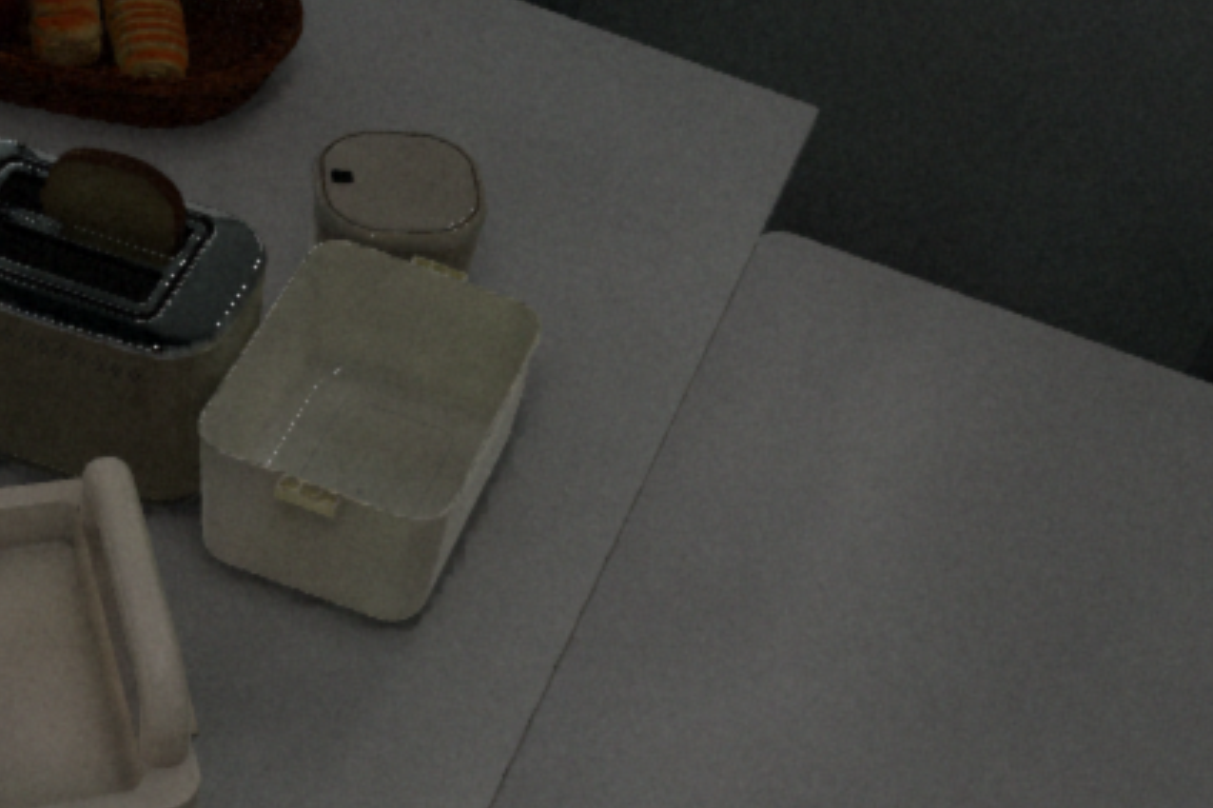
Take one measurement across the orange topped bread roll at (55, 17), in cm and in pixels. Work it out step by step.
Real span ≈ 6.0 cm
Opposite edges: (28, 17), (99, 17)
Apparent span = 99 - 28 = 71 px
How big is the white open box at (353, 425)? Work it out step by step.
Real span ≈ 27.1 cm
Opposite edges: (276, 579), (435, 262)
Apparent span = sqrt((435 - 276)^2 + (579 - 262)^2) = 355 px
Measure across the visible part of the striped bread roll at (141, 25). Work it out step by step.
Real span ≈ 6.5 cm
Opposite edges: (108, 32), (182, 18)
Apparent span = sqrt((182 - 108)^2 + (32 - 18)^2) = 75 px
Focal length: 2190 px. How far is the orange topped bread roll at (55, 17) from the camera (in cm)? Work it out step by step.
Distance from the camera = focal length * real span / apparent span = 2190 * 6.0 / 71 = 185.1 cm
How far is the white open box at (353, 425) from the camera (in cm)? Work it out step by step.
Distance from the camera = focal length * real span / apparent span = 2190 * 27.1 / 355 = 167.2 cm
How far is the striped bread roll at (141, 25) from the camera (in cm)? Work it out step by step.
Distance from the camera = focal length * real span / apparent span = 2190 * 6.5 / 75 = 189.8 cm
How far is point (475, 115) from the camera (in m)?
2.011
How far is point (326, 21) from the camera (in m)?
2.068
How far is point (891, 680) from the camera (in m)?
1.629
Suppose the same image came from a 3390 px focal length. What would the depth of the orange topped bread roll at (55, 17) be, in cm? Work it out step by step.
Distance from the camera = focal length * real span / apparent span = 3390 * 6.0 / 71 = 286.5 cm
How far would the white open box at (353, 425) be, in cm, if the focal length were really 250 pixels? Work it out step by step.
Distance from the camera = focal length * real span / apparent span = 250 * 27.1 / 355 = 19.1 cm
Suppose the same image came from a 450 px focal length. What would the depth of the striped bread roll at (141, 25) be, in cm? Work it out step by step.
Distance from the camera = focal length * real span / apparent span = 450 * 6.5 / 75 = 39.0 cm
